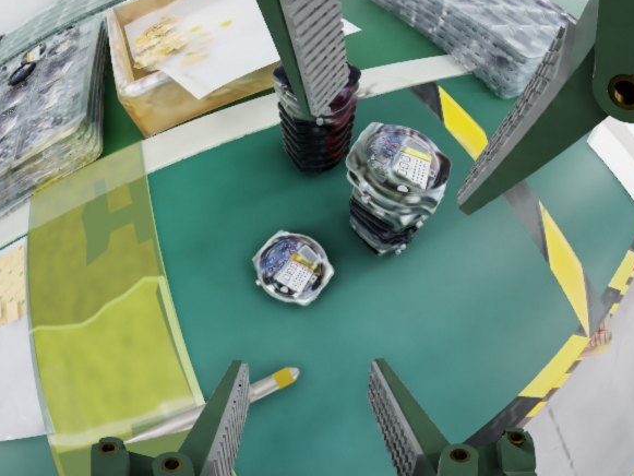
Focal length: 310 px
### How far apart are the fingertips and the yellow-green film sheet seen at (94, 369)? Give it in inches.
It measures 5.7 in.

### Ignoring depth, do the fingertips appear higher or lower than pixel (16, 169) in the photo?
The fingertips are lower in the photo.

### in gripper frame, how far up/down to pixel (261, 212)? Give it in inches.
The TCP, moving up or down in the gripper's frame to center on pixel (261, 212), needs to go 3.2 in up.

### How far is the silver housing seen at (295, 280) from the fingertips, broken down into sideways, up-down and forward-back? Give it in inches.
To get to the silver housing seen at (295, 280): 0.3 in left, 1.6 in up and 1.9 in forward.

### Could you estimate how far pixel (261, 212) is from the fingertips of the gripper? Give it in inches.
Distance is 4.8 in.

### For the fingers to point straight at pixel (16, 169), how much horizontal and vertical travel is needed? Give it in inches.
I'd say 10.1 in left and 4.7 in up.

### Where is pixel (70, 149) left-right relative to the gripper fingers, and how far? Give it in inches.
Something like 8.1 in left.

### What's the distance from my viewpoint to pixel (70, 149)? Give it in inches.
The camera is 8.7 in from pixel (70, 149).

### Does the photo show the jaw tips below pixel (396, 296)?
Yes.

